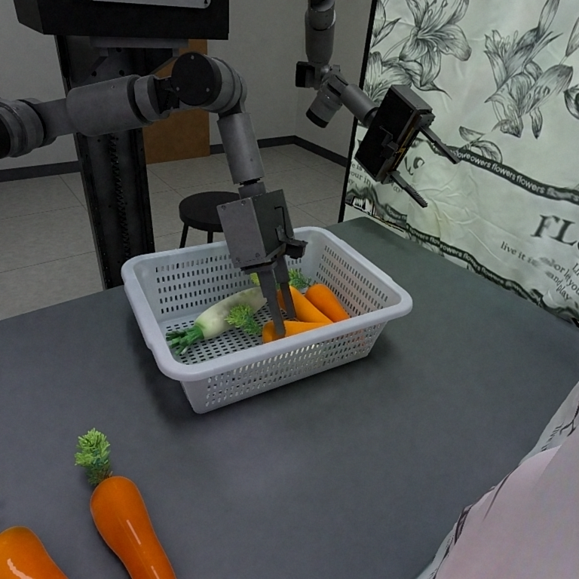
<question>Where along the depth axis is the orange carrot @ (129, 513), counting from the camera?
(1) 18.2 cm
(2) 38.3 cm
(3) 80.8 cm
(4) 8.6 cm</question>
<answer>(2) 38.3 cm</answer>
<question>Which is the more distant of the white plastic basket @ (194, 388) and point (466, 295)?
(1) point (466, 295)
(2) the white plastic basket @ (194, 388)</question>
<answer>(1) point (466, 295)</answer>
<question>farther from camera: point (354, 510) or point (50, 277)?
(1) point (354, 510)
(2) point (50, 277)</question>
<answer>(2) point (50, 277)</answer>
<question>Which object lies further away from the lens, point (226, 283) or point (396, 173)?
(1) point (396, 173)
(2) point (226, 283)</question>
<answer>(1) point (396, 173)</answer>
